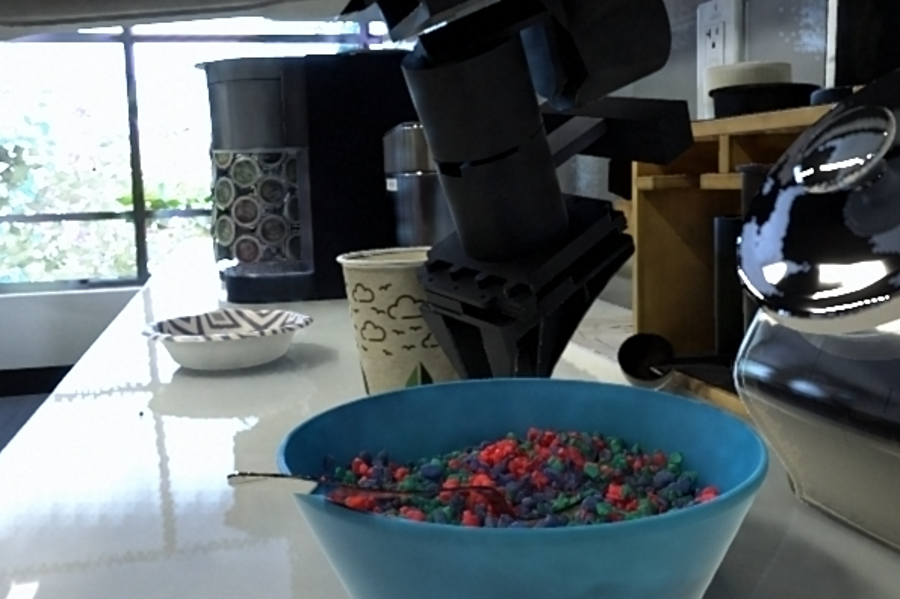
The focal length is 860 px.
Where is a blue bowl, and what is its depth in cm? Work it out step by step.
Position in the image: (642, 569)
Opposite edges: (315, 536), (733, 536)
Apparent span = 733 − 315 = 418 px
True span ≈ 12.9 cm
Depth = focal length × true span / apparent span = 860 × 12.9 / 418 = 26.5 cm
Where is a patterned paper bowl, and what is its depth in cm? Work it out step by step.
Position in the image: (262, 339)
Opposite edges: (146, 338), (291, 338)
Apparent span = 291 − 146 = 145 px
True span ≈ 12.4 cm
Depth = focal length × true span / apparent span = 860 × 12.4 / 145 = 73.5 cm
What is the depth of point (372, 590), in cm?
26.9
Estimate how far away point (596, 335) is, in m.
0.828
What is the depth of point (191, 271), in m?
1.602
